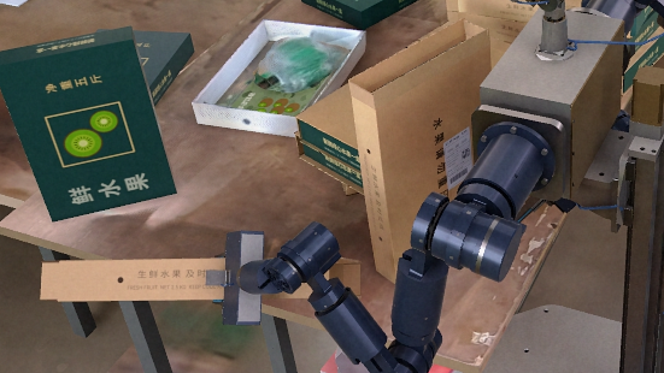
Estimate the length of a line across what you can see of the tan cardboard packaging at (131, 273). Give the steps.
Real size ≈ 7.3 cm
Edges: (131, 259), (132, 300)
Size in the image = √((132 - 131)² + (300 - 259)²) = 41 px
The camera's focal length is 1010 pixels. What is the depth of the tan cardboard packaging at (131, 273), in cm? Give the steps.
Depth = focal length × real size / size in the image = 1010 × 7.3 / 41 = 179.8 cm
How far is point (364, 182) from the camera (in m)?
2.052
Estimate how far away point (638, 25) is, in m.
2.643
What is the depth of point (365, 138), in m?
1.967
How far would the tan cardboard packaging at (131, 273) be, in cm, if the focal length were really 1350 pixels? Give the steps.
Depth = focal length × real size / size in the image = 1350 × 7.3 / 41 = 240.4 cm
